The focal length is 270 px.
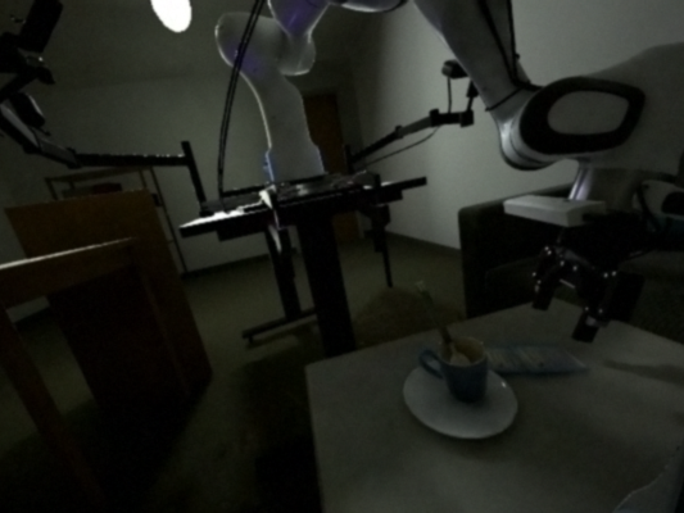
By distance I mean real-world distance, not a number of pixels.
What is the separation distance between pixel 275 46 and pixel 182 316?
3.776ft

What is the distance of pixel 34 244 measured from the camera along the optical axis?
924 millimetres

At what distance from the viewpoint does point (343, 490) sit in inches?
11.51

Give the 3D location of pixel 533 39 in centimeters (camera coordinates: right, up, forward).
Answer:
(94.0, 107.7, 137.3)

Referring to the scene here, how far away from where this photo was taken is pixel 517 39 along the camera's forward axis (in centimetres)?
144.4

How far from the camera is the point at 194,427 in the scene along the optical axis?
1013 mm

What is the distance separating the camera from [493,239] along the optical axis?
89.9 centimetres

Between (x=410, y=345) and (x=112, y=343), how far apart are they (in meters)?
1.253

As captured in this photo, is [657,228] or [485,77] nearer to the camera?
[657,228]

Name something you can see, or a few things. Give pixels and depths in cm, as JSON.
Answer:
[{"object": "tea sachet", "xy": [495, 362], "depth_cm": 43.3}, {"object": "packet", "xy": [555, 357], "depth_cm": 42.6}, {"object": "white plate", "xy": [502, 411], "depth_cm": 34.4}, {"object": "spoon", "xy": [440, 326], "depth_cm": 39.8}, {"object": "blue cup", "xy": [475, 381], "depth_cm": 34.8}]

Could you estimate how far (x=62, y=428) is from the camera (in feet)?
2.278

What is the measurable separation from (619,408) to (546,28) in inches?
67.20

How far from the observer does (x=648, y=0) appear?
987mm

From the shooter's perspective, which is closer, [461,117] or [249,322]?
[461,117]

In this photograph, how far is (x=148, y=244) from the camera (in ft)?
3.682

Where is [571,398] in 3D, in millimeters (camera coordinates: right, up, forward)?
(295, -184, 360)

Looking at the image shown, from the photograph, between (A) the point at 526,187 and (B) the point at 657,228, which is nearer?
(B) the point at 657,228

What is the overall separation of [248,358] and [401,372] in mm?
1197
